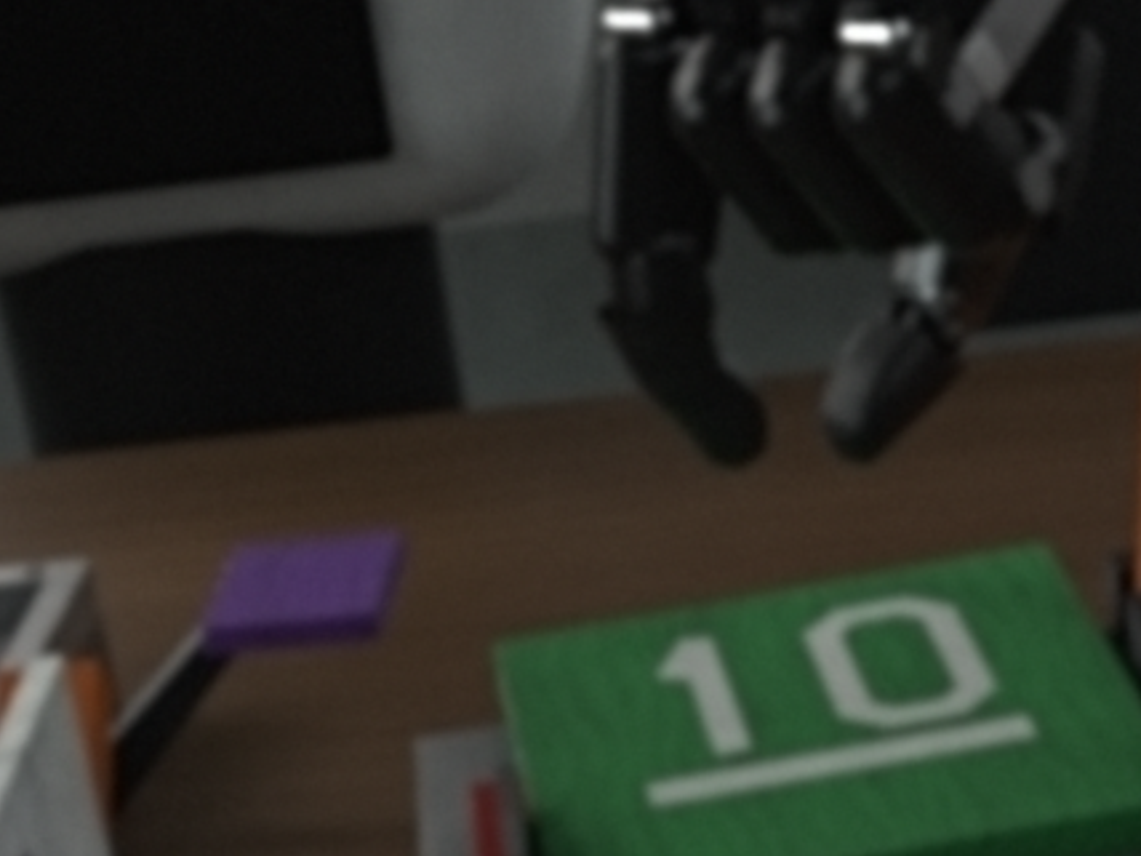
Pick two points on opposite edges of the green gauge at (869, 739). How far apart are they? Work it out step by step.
Actual size ≈ 11.2 cm
Edges: (528, 803), (1135, 690)
Apparent size = √((1135 − 528)² + (803 − 690)²) = 617 px
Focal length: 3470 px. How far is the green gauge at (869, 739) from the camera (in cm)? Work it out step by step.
Depth = focal length × actual size ÷ apparent size = 3470 × 11.2 ÷ 617 = 63.0 cm
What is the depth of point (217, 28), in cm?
102.9
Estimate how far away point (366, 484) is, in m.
1.009
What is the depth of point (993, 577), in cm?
68.4
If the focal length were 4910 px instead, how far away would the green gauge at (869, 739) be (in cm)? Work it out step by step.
Depth = focal length × actual size ÷ apparent size = 4910 × 11.2 ÷ 617 = 89.1 cm
